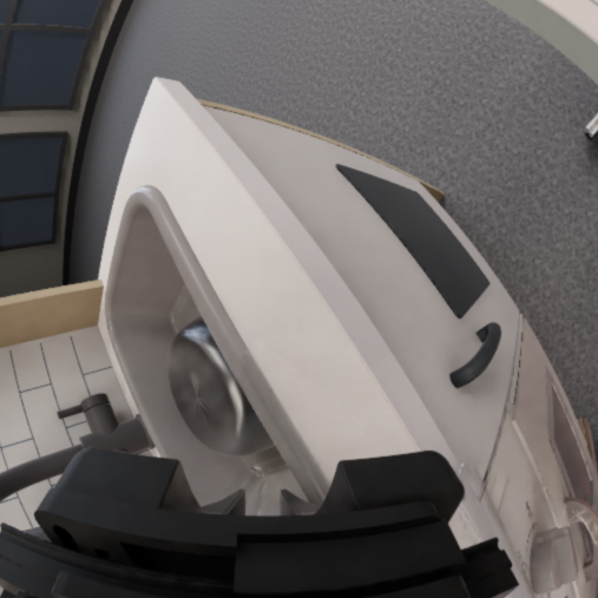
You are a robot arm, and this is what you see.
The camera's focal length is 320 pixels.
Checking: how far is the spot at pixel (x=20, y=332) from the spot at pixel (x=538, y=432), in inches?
18.7 in

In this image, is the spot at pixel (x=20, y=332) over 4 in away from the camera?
yes

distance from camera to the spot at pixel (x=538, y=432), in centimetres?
18.1 cm

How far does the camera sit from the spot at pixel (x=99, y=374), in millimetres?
285 mm

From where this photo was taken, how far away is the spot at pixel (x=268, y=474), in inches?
9.7 in

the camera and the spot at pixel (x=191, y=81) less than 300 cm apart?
yes

